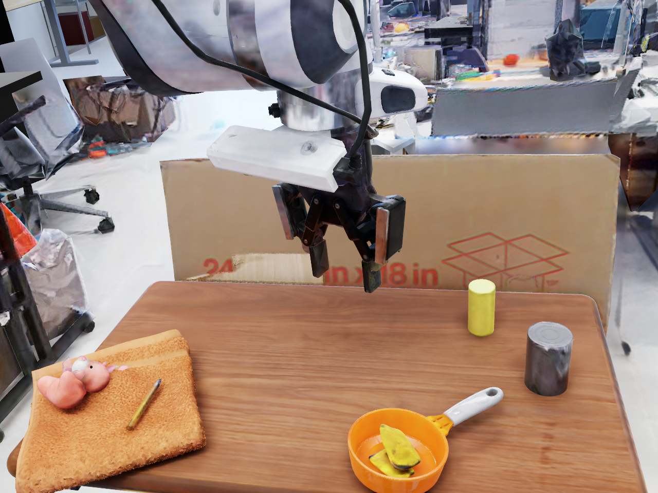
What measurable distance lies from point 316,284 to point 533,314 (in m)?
0.298

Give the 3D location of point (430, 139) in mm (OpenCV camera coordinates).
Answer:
(250, -263, 1584)

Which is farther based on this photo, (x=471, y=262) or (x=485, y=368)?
(x=471, y=262)

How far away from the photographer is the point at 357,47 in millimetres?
470

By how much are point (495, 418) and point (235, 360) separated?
11.73 inches

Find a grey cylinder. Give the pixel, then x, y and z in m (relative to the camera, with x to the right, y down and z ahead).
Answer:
(538, 375), at (0.208, 0.129, 0.639)

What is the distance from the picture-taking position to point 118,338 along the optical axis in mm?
805

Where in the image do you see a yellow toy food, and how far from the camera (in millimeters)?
(396, 438), 577 millimeters

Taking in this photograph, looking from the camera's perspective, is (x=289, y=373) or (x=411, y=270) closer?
(x=289, y=373)

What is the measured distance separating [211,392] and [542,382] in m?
0.346

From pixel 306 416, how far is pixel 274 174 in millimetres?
268

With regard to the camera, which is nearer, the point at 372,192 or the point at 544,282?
the point at 372,192

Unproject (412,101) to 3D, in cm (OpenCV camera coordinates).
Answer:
(7.2, -12.5, 55.7)

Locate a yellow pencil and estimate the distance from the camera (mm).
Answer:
[147,399], 653 mm

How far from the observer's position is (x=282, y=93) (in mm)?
552

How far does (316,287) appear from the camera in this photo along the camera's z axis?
2.850 feet

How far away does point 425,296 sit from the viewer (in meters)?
0.827

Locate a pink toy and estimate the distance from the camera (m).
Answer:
(82,381), 0.667 m

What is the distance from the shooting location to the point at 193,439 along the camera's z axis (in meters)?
0.611

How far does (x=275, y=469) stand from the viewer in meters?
0.595

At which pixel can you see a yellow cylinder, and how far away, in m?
[481,328], 0.736 m

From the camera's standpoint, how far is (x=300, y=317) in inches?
31.91
